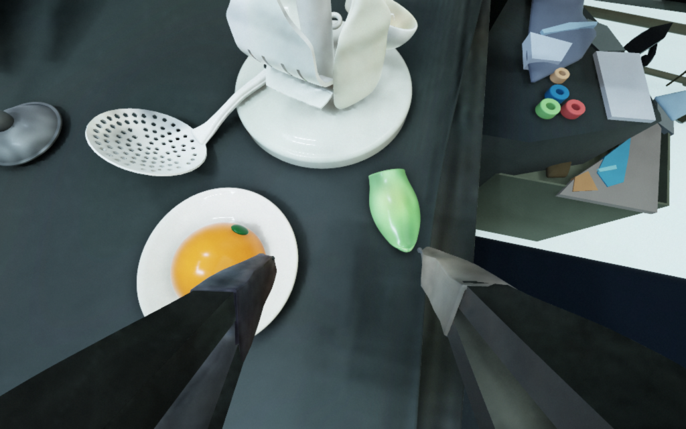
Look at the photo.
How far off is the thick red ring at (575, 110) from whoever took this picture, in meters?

0.453 meters.

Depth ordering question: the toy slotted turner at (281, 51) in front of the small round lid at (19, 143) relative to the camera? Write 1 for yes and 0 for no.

1

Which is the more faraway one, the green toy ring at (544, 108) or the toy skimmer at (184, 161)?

The green toy ring.

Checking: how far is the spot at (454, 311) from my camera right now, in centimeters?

7.2 centimeters.

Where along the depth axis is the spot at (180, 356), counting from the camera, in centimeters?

4.7 centimeters.

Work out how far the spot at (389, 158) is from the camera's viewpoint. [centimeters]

18.6 centimeters.

